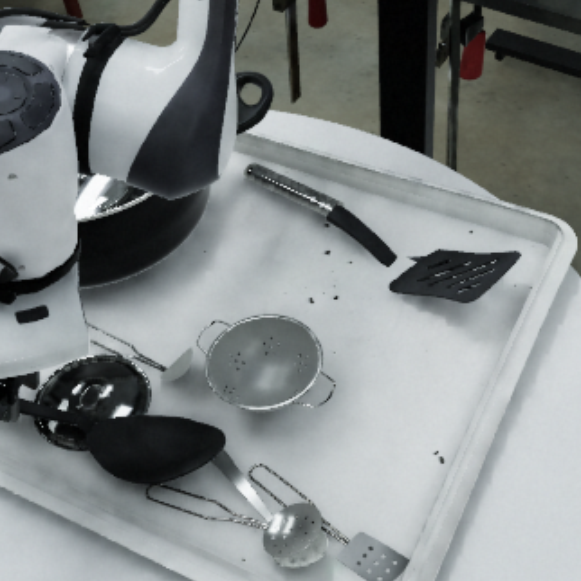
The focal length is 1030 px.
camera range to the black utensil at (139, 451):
851 millimeters
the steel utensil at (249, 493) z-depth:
812 millimeters
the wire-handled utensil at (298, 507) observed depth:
795 millimeters
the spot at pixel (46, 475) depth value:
821 millimeters
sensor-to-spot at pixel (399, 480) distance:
813 millimeters
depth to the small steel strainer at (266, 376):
890 millimeters
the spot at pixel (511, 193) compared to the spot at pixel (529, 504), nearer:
the spot at pixel (529, 504)
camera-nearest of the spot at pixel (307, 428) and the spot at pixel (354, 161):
the spot at pixel (307, 428)
